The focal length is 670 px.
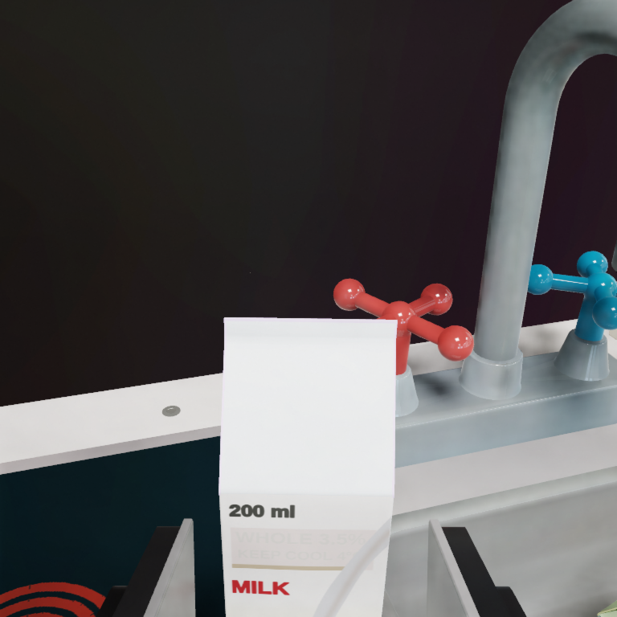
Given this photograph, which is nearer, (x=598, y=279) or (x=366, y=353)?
(x=366, y=353)

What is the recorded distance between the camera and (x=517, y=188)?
0.23 metres

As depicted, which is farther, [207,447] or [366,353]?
[207,447]

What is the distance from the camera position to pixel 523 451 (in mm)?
270

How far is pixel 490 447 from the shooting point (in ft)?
0.89

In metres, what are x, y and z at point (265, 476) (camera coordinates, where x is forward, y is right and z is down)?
(0.141, -0.009, 0.035)

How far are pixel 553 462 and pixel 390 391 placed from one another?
151 mm

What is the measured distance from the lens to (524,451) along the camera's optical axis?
0.884 feet

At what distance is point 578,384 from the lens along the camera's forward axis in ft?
0.90

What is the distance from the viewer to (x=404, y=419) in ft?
0.83

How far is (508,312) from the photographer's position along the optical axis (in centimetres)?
25.2

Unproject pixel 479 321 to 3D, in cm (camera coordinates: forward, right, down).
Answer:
(26.1, 6.6, 0.5)

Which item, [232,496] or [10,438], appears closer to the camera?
[232,496]

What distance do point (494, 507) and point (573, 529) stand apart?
0.04 m

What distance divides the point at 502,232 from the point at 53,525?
0.609 feet

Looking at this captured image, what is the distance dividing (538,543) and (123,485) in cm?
15.5

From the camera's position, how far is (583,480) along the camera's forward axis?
25.0 cm

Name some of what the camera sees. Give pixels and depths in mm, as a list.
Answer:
- white milk box (283, 557): 149 mm
- faucet spout (551, 59): 205 mm
- red faucet handle (450, 345): 229 mm
- blue faucet handle (605, 317): 245 mm
